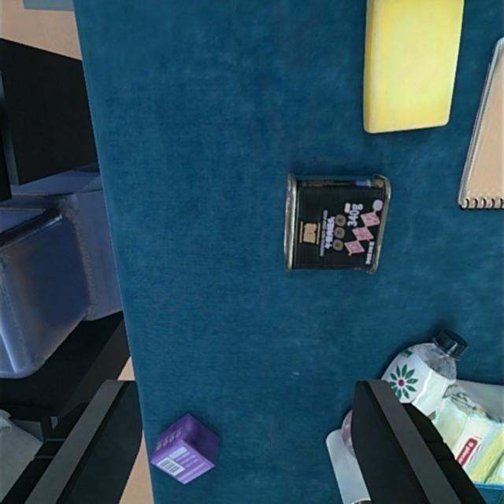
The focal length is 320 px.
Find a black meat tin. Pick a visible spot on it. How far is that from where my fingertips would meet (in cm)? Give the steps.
Where the fingertips would meet: at (246, 414), depth ≈ 8.4 cm
Black meat tin: at (316, 238), depth ≈ 31.6 cm
Ahead = object depth − fingertip depth = 31.6 − 8.4 = 23.2 cm
Right of the fingertips ≈ 6.4 cm
Down from the fingertips ≈ -5.6 cm
Straight-line distance = √(ahead² + right² + down²) = √(23.2² + 6.4² + (-5.6)²) = 24.7 cm
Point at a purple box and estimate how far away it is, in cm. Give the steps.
Pixel: (197, 453)
Opposite edges: (162, 432), (208, 469)
Size in pixels = √((208 − 162)² + (469 − 432)²) = 59 px
True size ≈ 8.9 cm
Distance = focal length × true size ÷ size in pixels = 320 × 8.9 ÷ 59 = 48.3 cm
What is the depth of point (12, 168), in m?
0.348
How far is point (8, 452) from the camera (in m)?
0.455
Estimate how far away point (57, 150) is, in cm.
41.4
